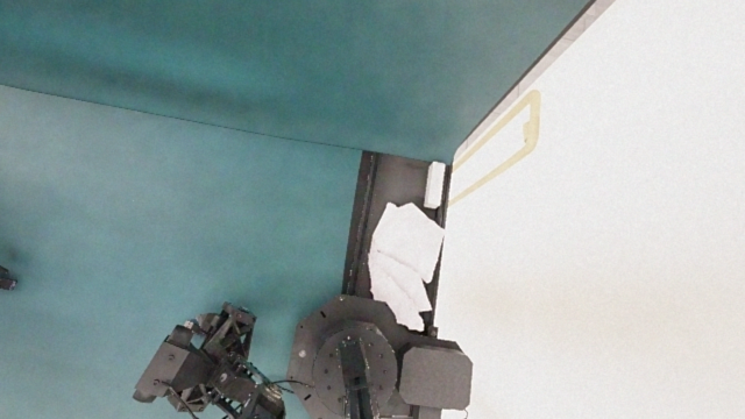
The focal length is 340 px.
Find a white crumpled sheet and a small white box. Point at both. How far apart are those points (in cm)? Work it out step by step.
White crumpled sheet: pixel (392, 236), depth ≈ 64.4 cm
Small white box: pixel (438, 168), depth ≈ 66.9 cm
Difference in the image plane ≈ 16.1 cm
Depth difference = 66.9 − 64.4 = 2.5 cm
Straight-line distance = √(difference in the image plane² + depth difference²) = √(16.1² + 2.5²) = 16.3 cm
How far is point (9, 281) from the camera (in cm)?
56.1
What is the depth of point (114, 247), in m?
0.600
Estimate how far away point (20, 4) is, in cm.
46.4
